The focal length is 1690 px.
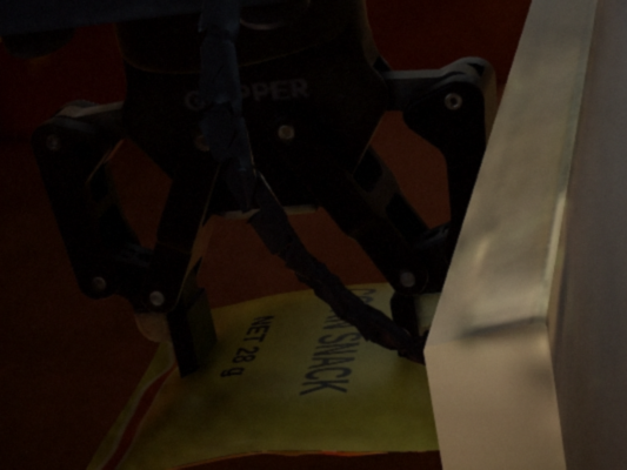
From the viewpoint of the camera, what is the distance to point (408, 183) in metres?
0.872

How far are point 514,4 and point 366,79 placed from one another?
0.531 meters

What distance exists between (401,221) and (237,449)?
0.089m

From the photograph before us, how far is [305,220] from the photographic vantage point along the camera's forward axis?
846 millimetres

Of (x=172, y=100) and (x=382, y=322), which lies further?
(x=172, y=100)

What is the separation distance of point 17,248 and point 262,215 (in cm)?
53.4

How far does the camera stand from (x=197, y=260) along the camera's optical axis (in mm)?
534

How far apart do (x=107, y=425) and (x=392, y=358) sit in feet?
0.588

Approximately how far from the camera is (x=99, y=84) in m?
1.069

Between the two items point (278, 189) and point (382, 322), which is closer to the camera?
point (382, 322)

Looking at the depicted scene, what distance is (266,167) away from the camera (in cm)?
50.4

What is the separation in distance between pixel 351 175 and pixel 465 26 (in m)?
0.531

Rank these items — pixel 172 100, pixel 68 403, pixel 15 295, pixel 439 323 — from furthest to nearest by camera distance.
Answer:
1. pixel 15 295
2. pixel 68 403
3. pixel 172 100
4. pixel 439 323

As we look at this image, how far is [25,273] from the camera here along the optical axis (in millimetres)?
843

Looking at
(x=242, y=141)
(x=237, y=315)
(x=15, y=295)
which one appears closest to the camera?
(x=242, y=141)

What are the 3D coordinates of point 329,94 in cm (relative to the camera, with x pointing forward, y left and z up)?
(49.0, -0.5, 4.1)

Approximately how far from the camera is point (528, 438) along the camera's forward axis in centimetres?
25.5

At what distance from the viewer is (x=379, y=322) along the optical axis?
1.220ft

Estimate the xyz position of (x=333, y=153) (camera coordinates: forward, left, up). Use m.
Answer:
(0.495, -0.006, 0.024)

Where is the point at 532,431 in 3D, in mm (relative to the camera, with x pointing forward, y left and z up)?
(254, -33, -30)

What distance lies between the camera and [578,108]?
1.131 ft

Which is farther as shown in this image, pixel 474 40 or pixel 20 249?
pixel 474 40

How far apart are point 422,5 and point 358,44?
0.535m
